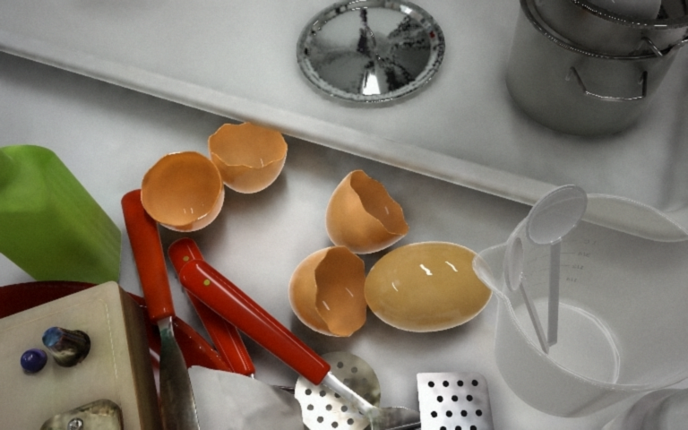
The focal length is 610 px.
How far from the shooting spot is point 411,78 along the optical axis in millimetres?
400

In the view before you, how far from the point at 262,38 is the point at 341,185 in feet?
0.54

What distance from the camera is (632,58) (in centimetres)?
30.7

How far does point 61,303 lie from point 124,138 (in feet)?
0.47

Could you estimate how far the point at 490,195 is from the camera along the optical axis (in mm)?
357

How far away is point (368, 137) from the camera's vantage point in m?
0.35

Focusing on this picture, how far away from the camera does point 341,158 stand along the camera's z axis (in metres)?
0.38

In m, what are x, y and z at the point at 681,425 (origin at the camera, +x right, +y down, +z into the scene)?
(0.120, 0.075, 0.219)

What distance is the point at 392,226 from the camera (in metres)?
0.34

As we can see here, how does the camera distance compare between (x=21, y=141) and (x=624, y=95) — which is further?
(x=21, y=141)

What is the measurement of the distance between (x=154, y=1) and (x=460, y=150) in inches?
10.14

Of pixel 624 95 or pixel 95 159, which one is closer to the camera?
pixel 624 95

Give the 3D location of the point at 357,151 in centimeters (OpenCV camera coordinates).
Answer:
(0.8, -3.6, 34.6)

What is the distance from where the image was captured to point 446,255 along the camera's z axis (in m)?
0.29

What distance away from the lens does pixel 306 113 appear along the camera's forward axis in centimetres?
39.2

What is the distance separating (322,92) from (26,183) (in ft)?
0.63

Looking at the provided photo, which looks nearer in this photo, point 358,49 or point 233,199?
point 233,199
